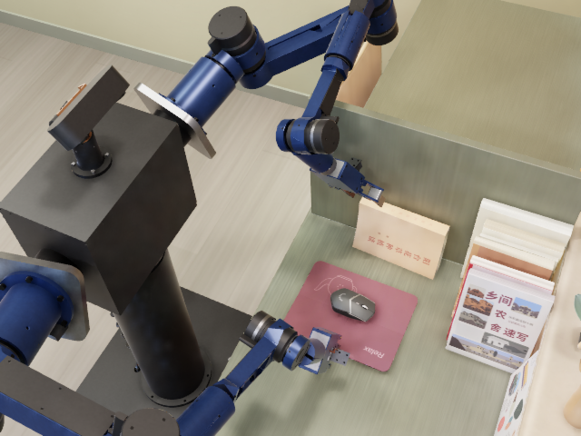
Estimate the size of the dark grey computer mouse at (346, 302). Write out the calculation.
Real size ~ 10.6 cm
Edges: (330, 295), (373, 314)
Size in the image = sqrt((373 - 330)**2 + (314 - 295)**2) = 47 px
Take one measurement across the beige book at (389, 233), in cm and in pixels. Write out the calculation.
Real size ~ 21.1 cm
Edges: (357, 222), (442, 253)
Size in the image = sqrt((442 - 357)**2 + (253 - 222)**2) = 90 px
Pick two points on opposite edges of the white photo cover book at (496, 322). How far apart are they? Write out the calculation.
Real size ~ 16.4 cm
Edges: (457, 309), (538, 336)
Size in the image = sqrt((538 - 457)**2 + (336 - 309)**2) = 85 px
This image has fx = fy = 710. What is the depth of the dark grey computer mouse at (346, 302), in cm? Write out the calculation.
Depth = focal length * real size / size in the image = 710 * 10.6 / 47 = 160.1 cm
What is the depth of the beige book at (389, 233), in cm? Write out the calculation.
Depth = focal length * real size / size in the image = 710 * 21.1 / 90 = 166.5 cm
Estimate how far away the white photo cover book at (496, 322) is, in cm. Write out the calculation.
Depth = focal length * real size / size in the image = 710 * 16.4 / 85 = 137.0 cm
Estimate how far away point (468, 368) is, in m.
1.526
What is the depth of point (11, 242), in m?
2.684
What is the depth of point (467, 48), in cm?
213.7
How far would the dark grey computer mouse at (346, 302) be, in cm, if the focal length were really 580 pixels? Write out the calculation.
Depth = focal length * real size / size in the image = 580 * 10.6 / 47 = 130.8 cm
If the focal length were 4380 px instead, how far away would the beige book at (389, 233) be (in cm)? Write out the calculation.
Depth = focal length * real size / size in the image = 4380 * 21.1 / 90 = 1026.9 cm
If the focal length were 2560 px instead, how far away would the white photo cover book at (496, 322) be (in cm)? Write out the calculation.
Depth = focal length * real size / size in the image = 2560 * 16.4 / 85 = 493.9 cm
